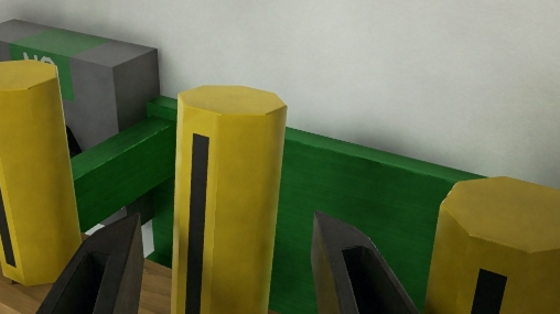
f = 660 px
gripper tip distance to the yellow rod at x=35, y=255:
4.8 centimeters
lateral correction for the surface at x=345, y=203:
3.2 centimeters right
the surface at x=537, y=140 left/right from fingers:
7.3 centimeters right
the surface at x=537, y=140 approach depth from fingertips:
5.5 centimeters
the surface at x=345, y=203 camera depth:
18.6 centimeters
